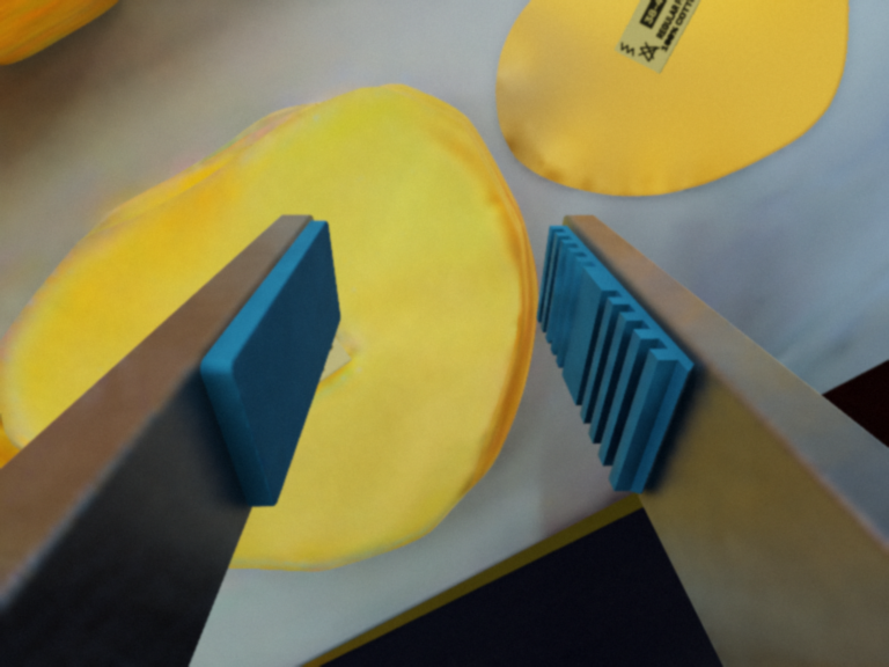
**if the hand moves 50 millimeters straight ahead, does it still fall short of the spot at 336,262
Yes or no?**
Yes.

**How far do I need to slide sideways to line up with the spot at 336,262? Give it in millimeters. Just the number. Use signs: + is left.**
35

**Give me the side offset to the spot at 523,163, measured from the fingertips. Give it in millimeters. Just the number. Positive means left.**
-47

**Operator question: is the spot at 373,314 to the gripper's left in this view? Yes or no?**
Yes.

**Please report the up or down distance, in the wrist camera image, between the gripper's pointing line and the spot at 373,314. Give it in millimeters. Just the number. Positive means up.**
-40

